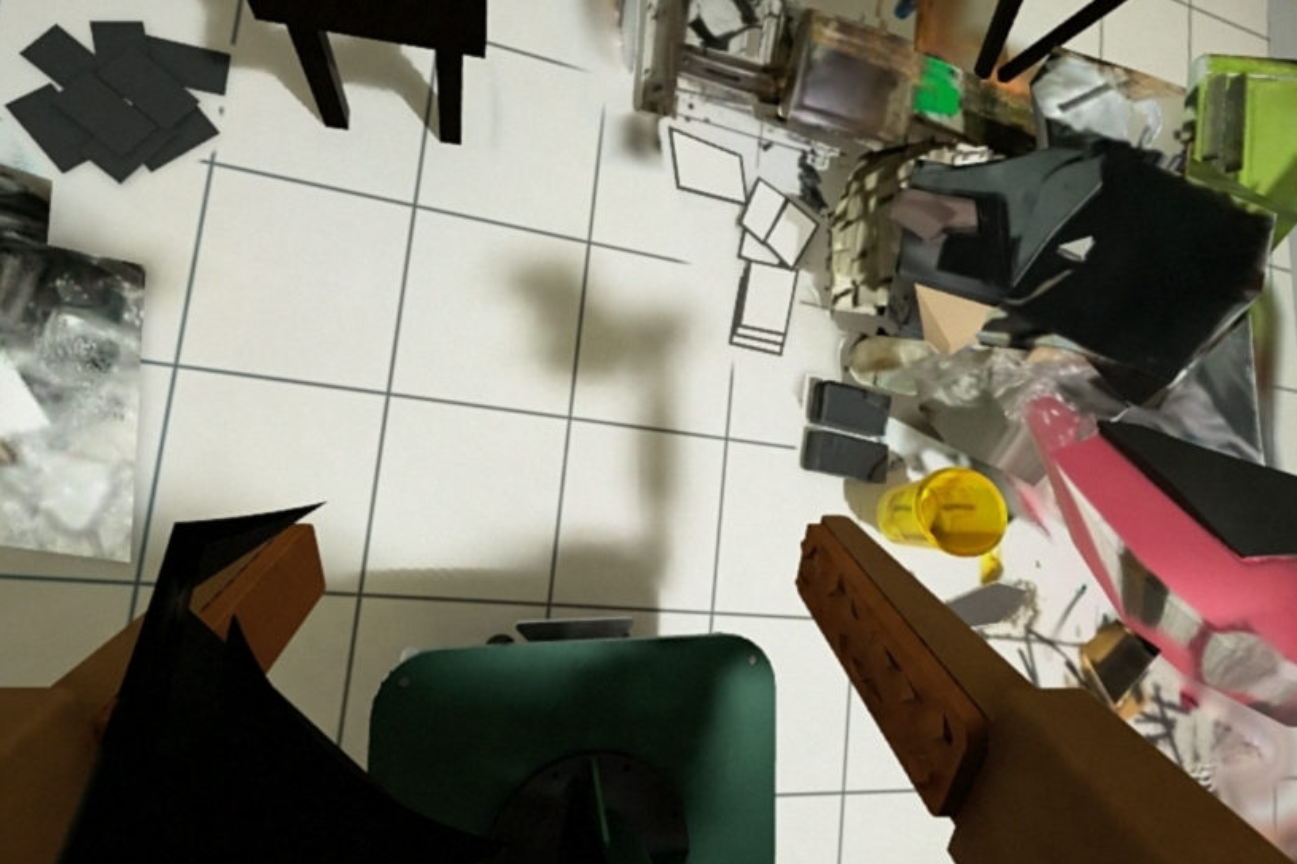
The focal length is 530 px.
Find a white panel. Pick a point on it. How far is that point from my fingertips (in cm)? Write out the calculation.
Where the fingertips would meet: pixel (557, 559), depth ≈ 8.1 cm
White panel: pixel (769, 295), depth ≈ 99.3 cm
Forward = object depth − fingertip depth = 99.3 − 8.1 = 91.2 cm
Right of the fingertips ≈ 35.8 cm
Down from the fingertips ≈ -27.2 cm
Distance = √(forward² + right² + down²) = √(91.2² + 35.8² + (-27.2)²) = 101.7 cm
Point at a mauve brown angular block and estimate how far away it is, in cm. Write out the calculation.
Pixel: (934, 215)
Opposite edges: (889, 216), (975, 205)
Apparent size = √((975 − 889)² + (216 − 205)²) = 87 px
True size ≈ 13.9 cm
Distance from the camera = focal length × true size ÷ apparent size = 530 × 13.9 ÷ 87 = 84.7 cm
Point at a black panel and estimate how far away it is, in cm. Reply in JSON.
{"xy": [116, 166], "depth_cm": 76.0}
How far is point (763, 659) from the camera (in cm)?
69.0
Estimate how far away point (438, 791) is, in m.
0.59
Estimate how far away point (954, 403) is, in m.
0.85
